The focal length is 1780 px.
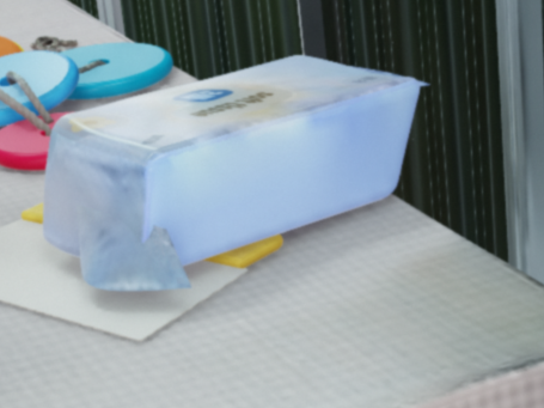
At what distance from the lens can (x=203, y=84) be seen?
3.740 ft

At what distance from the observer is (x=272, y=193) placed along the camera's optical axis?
3.491 feet

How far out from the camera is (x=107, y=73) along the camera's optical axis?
4.609ft

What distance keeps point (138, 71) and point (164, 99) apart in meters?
0.303

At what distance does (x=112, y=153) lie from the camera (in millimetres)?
1030

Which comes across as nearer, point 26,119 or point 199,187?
point 199,187

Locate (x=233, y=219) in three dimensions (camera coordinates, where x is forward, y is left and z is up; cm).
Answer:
(104.8, 2.3, -0.9)

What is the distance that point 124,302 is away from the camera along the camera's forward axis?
3.352 ft

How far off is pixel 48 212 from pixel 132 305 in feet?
0.317

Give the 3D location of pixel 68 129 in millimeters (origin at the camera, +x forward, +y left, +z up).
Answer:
(1068, 123, 45)

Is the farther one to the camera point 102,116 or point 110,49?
point 110,49

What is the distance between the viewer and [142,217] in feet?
3.311

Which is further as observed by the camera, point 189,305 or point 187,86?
point 187,86

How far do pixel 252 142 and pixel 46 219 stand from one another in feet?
0.447

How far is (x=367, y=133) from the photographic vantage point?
110.4 cm

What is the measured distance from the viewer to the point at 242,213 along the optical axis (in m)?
1.051

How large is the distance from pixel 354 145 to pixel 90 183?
0.169 metres
